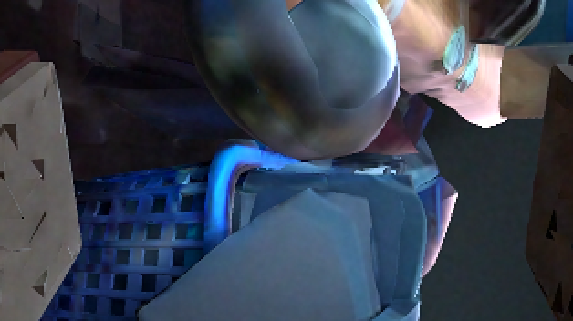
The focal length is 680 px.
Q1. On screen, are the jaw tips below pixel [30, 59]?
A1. Yes.

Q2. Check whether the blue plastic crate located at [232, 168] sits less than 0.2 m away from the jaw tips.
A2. no

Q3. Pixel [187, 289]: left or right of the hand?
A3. I'm going with left.

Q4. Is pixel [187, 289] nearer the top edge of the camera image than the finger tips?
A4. No.

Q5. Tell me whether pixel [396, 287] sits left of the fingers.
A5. no

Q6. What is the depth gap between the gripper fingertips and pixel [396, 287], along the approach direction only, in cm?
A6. It's 31.5 cm.

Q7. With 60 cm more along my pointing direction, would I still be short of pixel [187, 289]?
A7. no

